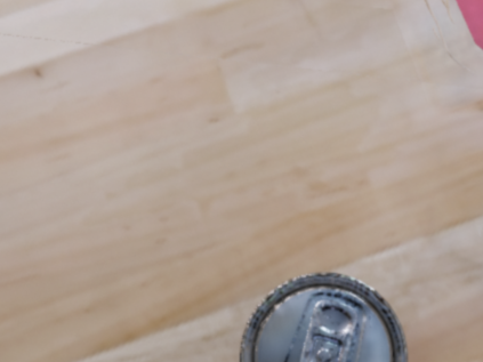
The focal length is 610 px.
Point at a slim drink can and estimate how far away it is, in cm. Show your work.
Pixel: (303, 356)
Endpoints: (239, 358), (407, 358)
Size in the image = 407 - 239 = 168 px
True size ~ 5.2 cm
Depth = focal length * true size / size in the image = 610 * 5.2 / 168 = 18.9 cm
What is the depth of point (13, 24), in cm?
34.9
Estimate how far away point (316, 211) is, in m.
0.330
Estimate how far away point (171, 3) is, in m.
0.351
